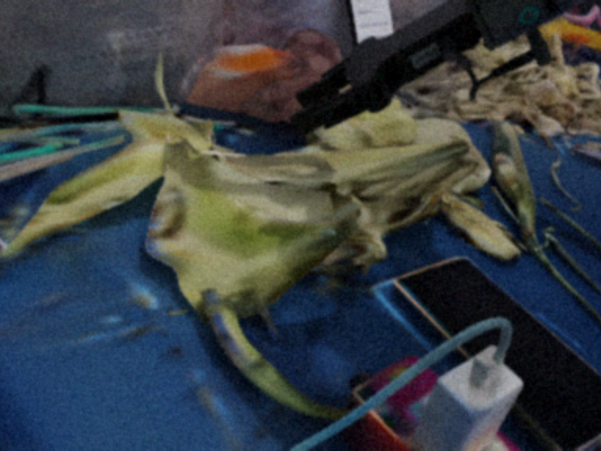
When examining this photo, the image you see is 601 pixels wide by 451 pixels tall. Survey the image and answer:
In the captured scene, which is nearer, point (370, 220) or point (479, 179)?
point (370, 220)

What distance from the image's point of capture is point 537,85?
0.726m

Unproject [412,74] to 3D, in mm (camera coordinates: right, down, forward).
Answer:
(82, -111, 417)

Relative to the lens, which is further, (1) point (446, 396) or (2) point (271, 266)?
(2) point (271, 266)

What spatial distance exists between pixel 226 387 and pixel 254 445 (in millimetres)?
44

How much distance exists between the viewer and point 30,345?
367 mm

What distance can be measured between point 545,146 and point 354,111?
379 millimetres

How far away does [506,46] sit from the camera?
790mm

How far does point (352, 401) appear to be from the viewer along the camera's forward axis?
325mm

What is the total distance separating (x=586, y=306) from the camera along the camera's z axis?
1.517ft

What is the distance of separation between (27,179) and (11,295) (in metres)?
0.152

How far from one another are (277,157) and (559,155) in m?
0.382

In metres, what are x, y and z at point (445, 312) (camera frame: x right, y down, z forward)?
(0.108, 0.065, 0.425)

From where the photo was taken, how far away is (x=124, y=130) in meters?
0.602

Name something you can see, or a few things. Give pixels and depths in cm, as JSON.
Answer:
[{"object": "charging cable", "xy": [431, 356], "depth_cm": 25.0}, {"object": "long green rolled husk", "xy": [509, 155], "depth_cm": 60.7}]

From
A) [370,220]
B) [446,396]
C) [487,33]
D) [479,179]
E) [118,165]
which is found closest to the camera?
[446,396]

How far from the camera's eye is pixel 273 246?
0.427 m

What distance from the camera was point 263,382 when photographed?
35.0 centimetres
